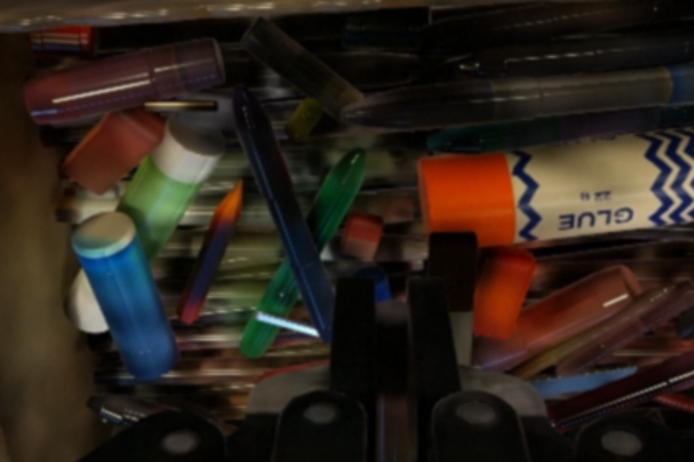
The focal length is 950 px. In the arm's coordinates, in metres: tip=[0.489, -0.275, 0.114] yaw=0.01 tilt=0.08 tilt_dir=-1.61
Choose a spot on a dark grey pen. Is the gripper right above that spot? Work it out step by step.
Dark grey pen: pixel (420, 115)
Where the gripper would land: (383, 115)
Gap right in the image: about 0.007 m
Gap up in the image: about 0.019 m
Image right, in the arm's axes = (cos(yaw), sin(yaw)) = (cos(0.01), sin(0.01)) = (1.000, 0.010)
Image up, in the arm's axes = (-sin(yaw), cos(yaw)) = (-0.010, 1.000)
Move = gap right * image right + gap up * image up = 0.007 * (1.000, 0.010) + 0.019 * (-0.010, 1.000) = (0.007, 0.019) m
Target = tip + move = (0.489, -0.275) + (0.007, 0.019) = (0.496, -0.256) m
Distance to move = sqrt(0.007^2 + 0.019^2) = 0.02025 m
Lined up (within 0.02 m)? 0.02025 >= 0.02, so no
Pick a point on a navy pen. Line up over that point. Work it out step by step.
Navy pen: pixel (285, 217)
Where the gripper would land: (383, 115)
Gap right in the image: about -0.025 m
Gap up in the image: about -0.012 m
Image right, in the arm's axes = (cos(yaw), sin(yaw)) = (cos(0.01), sin(0.01)) = (1.000, 0.010)
Image up, in the arm's axes = (-sin(yaw), cos(yaw)) = (-0.010, 1.000)
Move = gap right * image right + gap up * image up = -0.025 * (1.000, 0.010) + (-0.012) * (-0.010, 1.000) = (-0.025, -0.012) m
Target = tip + move = (0.489, -0.275) + (-0.025, -0.012) = (0.464, -0.287) m
Distance to move = sqrt((-0.025)^2 + (-0.012)^2) = 0.028 m
Lined up before moving (within 0.02 m)? 0.028 >= 0.02, so no
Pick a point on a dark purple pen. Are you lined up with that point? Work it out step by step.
Dark purple pen: pixel (619, 400)
Where the gripper would land: (383, 115)
Gap right in the image: about 0.067 m
Gap up in the image: about -0.075 m
Image right, in the arm's axes = (cos(yaw), sin(yaw)) = (cos(0.01), sin(0.01)) = (1.000, 0.010)
Image up, in the arm's axes = (-sin(yaw), cos(yaw)) = (-0.010, 1.000)
Move = gap right * image right + gap up * image up = 0.067 * (1.000, 0.010) + (-0.075) * (-0.010, 1.000) = (0.068, -0.074) m
Target = tip + move = (0.489, -0.275) + (0.068, -0.074) = (0.557, -0.349) m
Distance to move = sqrt(0.068^2 + (-0.074)^2) = 0.100 m
Lined up (within 0.02 m)? 0.100 >= 0.02, so no
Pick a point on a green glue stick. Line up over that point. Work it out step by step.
Green glue stick: pixel (180, 165)
Where the gripper would land: (383, 115)
Gap right in the image: about -0.051 m
Gap up in the image: about -0.001 m
Image right, in the arm's axes = (cos(yaw), sin(yaw)) = (cos(0.01), sin(0.01)) = (1.000, 0.010)
Image up, in the arm's axes = (-sin(yaw), cos(yaw)) = (-0.010, 1.000)
Move = gap right * image right + gap up * image up = -0.051 * (1.000, 0.010) + (-0.001) * (-0.010, 1.000) = (-0.051, -0.002) m
Target = tip + move = (0.489, -0.275) + (-0.051, -0.002) = (0.438, -0.277) m
Distance to move = sqrt((-0.051)^2 + (-0.002)^2) = 0.051 m
Lined up before moving (within 0.02 m)? 0.051 >= 0.02, so no
